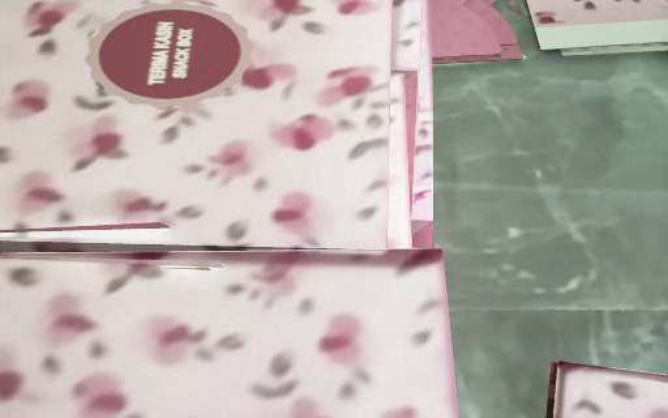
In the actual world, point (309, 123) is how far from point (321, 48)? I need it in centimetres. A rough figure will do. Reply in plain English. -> The Euclidean distance from point (309, 123) to point (321, 48) measures 3 centimetres.
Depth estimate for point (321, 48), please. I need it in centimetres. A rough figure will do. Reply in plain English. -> Point (321, 48) appears at a camera distance of 44 centimetres.
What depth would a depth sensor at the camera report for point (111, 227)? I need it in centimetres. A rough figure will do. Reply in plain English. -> The z-distance from the camera to point (111, 227) is 40 centimetres.
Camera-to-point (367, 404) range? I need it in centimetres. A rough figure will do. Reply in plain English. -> From where the picture was taken, point (367, 404) is about 36 centimetres away.
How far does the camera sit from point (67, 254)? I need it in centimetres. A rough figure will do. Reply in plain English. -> Along the camera's viewing axis, point (67, 254) is 39 centimetres out.
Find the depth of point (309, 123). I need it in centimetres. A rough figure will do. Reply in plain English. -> The camera sees point (309, 123) at a depth of 42 centimetres.
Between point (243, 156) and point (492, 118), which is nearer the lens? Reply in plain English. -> Measured from the camera, the closer of point (492, 118) and point (243, 156) is point (243, 156).
